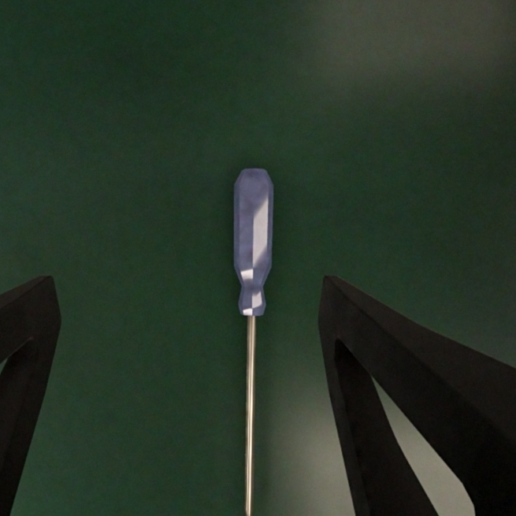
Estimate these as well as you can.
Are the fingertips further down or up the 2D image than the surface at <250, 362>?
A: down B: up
B: up
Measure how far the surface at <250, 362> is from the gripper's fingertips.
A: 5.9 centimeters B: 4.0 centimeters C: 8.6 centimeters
C: 8.6 centimeters
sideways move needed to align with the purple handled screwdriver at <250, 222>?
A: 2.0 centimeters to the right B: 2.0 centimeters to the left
A: 2.0 centimeters to the right
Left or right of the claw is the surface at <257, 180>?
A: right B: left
A: right
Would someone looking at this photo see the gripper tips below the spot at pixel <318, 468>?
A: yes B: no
B: no
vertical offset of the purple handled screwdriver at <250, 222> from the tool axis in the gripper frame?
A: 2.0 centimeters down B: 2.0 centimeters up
A: 2.0 centimeters down
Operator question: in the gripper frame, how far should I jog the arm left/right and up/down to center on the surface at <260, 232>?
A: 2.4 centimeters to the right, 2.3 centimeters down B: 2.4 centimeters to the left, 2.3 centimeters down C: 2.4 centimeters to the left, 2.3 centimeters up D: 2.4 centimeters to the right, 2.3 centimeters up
A: 2.4 centimeters to the right, 2.3 centimeters down
